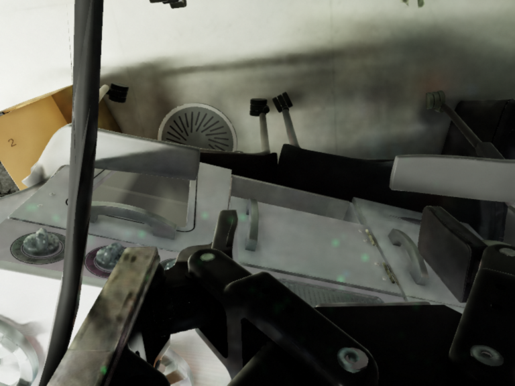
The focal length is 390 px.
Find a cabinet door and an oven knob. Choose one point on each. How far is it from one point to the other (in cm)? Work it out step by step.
Cabinet door: pixel (329, 253), depth ≈ 56.1 cm
Oven knob: pixel (47, 242), depth ≈ 41.3 cm
Offset across the image ≈ 32.6 cm
Depth offset = 56.1 - 41.3 = 14.8 cm
Straight-line distance = √(offset across the image² + depth offset²) = √(32.6² + 14.8²) = 35.8 cm
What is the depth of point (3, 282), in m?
0.380
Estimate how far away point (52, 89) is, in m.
1.189
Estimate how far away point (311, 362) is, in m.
0.076
